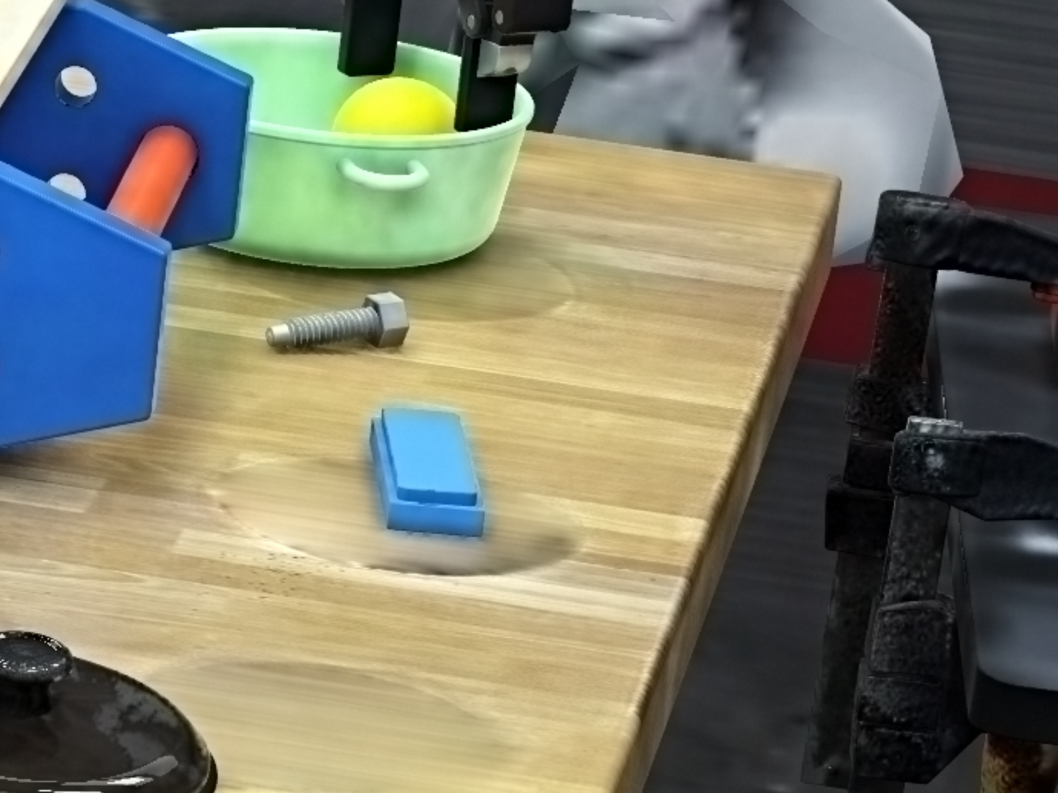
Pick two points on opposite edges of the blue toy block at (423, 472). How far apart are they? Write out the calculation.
Actual size ≈ 3.3 cm
Endpoints: (377, 482), (473, 463)
Apparent size = sqrt((473 - 377)^2 + (482 - 463)^2) = 98 px
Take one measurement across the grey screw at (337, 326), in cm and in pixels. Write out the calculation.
Actual size ≈ 5.3 cm
Endpoints: (266, 337), (407, 317)
Apparent size = sqrt((407 - 266)^2 + (337 - 317)^2) = 142 px
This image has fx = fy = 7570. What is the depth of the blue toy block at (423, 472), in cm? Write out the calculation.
Distance from the camera = focal length * actual size / apparent size = 7570 * 3.3 / 98 = 254.9 cm
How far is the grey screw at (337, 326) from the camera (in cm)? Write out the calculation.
Distance from the camera = focal length * actual size / apparent size = 7570 * 5.3 / 142 = 282.5 cm
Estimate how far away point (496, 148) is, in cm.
279.5
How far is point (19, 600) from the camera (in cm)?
239.5
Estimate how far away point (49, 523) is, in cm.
247.3
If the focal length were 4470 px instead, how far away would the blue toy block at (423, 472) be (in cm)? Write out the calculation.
Distance from the camera = focal length * actual size / apparent size = 4470 * 3.3 / 98 = 150.5 cm
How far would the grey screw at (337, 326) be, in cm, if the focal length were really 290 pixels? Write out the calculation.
Distance from the camera = focal length * actual size / apparent size = 290 * 5.3 / 142 = 10.8 cm
